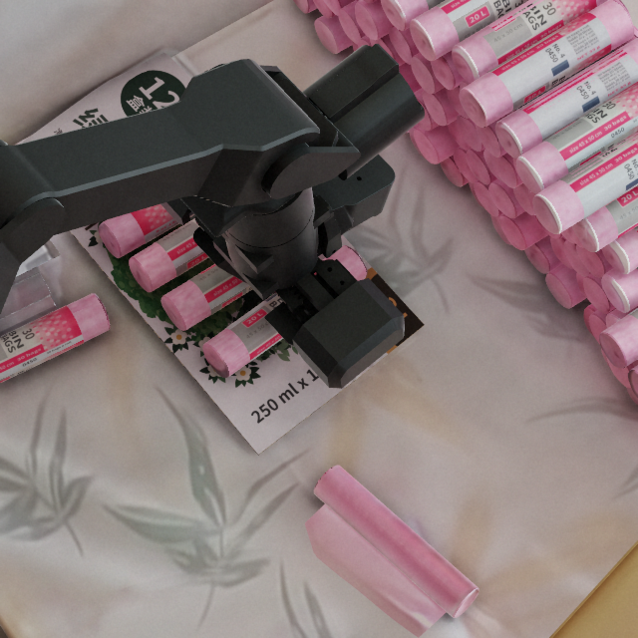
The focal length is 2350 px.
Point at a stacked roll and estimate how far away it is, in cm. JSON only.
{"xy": [512, 93], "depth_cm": 147.9}
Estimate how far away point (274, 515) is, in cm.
151.7
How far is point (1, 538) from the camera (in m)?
1.505
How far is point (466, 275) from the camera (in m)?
1.601
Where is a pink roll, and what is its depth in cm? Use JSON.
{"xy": [63, 330], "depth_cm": 154.6}
